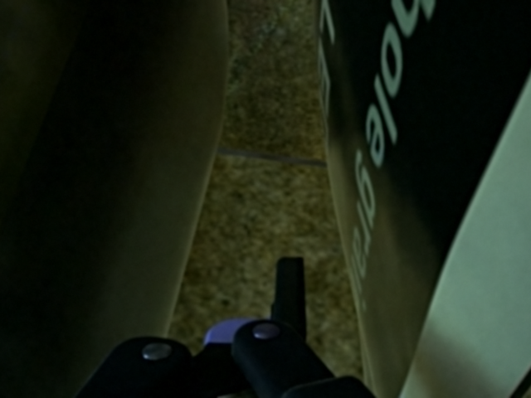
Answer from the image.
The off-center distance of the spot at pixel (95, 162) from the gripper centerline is 9.3 centimeters left.
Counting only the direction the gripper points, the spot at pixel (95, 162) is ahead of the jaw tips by 5.4 centimeters.
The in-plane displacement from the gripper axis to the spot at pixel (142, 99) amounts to 8.5 centimeters left and 3.0 centimeters up.
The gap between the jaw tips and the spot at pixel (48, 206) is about 10.5 centimeters.
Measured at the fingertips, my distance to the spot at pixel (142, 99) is 12.9 centimeters.
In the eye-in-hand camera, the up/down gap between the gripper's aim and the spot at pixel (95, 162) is 1.7 centimeters up.
